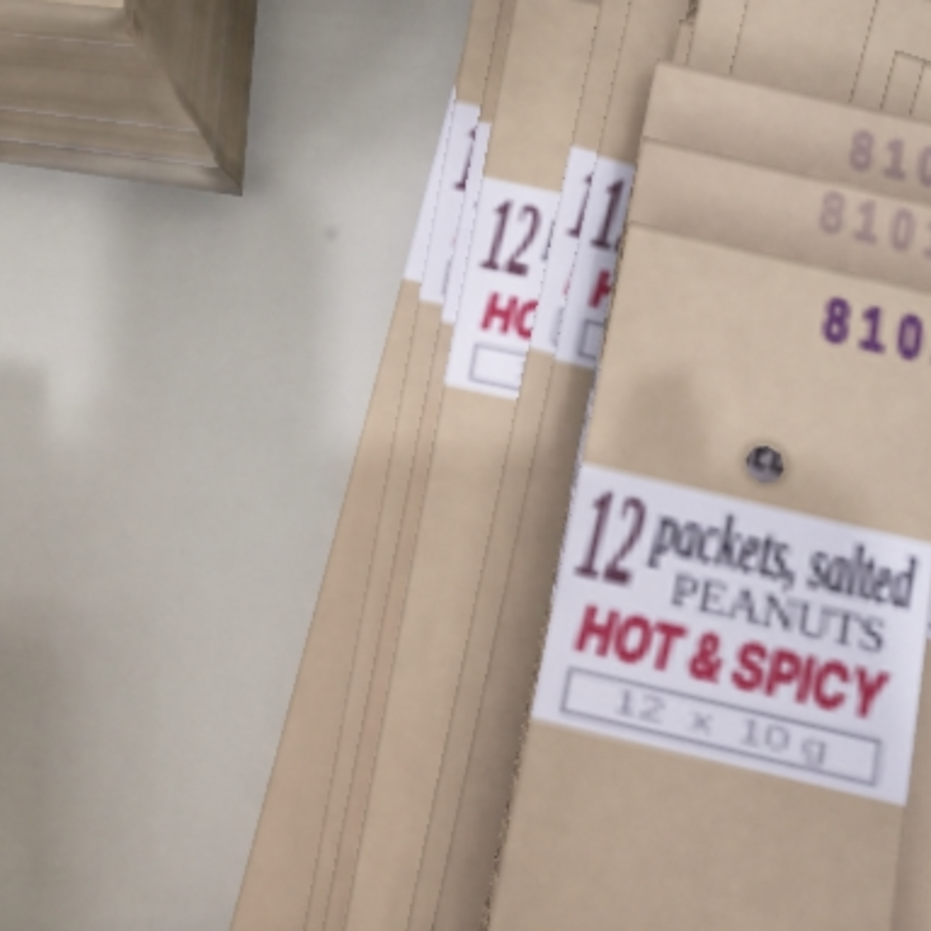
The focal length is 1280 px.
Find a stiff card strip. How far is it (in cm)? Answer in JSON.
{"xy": [747, 733], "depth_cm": 14.7}
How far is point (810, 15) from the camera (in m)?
0.183
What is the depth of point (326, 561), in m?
0.168
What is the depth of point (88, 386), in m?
0.171
